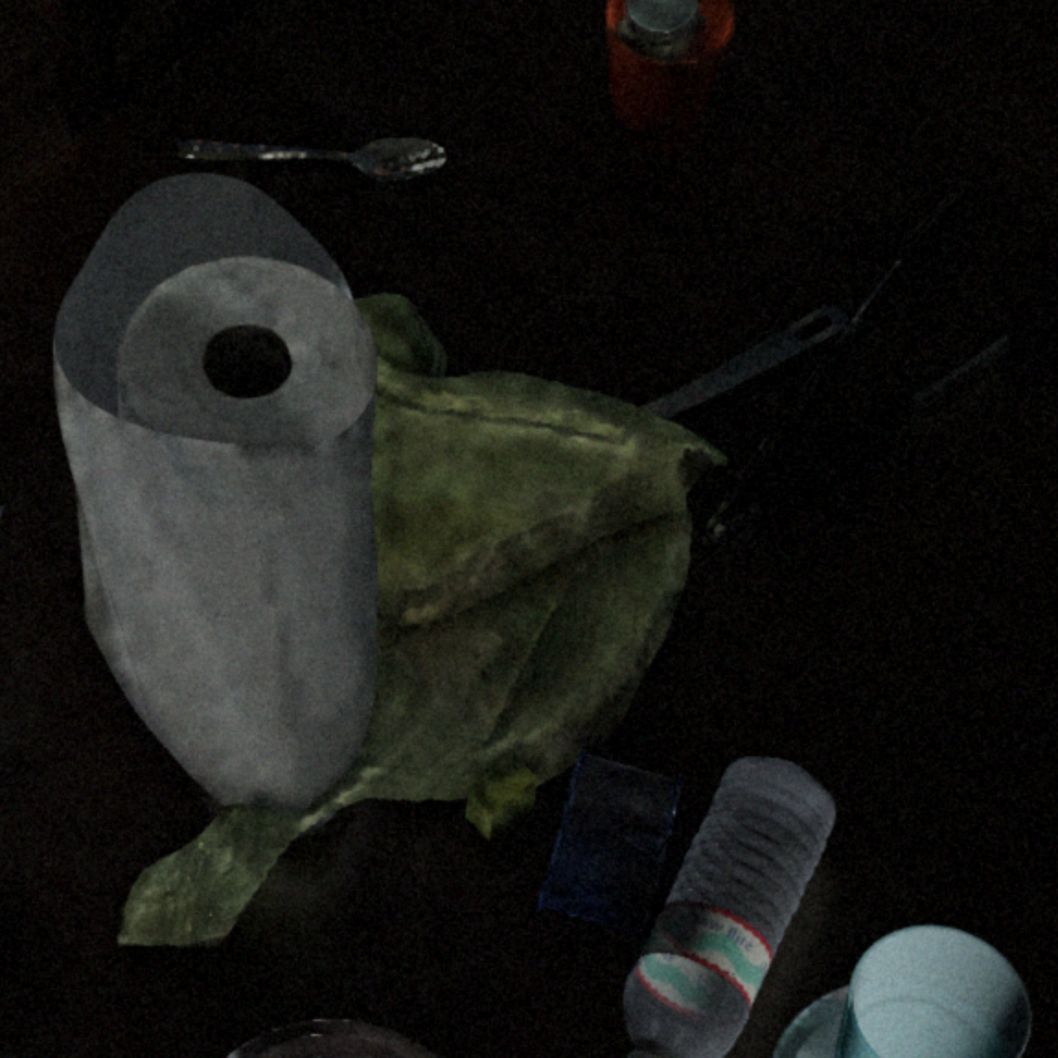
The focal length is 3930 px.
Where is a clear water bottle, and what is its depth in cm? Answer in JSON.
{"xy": [751, 854], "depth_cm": 201.5}
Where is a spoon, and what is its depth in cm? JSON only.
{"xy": [392, 162], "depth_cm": 235.1}
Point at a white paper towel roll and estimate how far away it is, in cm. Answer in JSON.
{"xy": [232, 543], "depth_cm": 191.9}
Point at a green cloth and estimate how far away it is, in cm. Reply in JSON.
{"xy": [464, 609], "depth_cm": 212.8}
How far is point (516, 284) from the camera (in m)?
2.303
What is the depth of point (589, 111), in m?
2.378
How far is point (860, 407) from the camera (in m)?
2.254
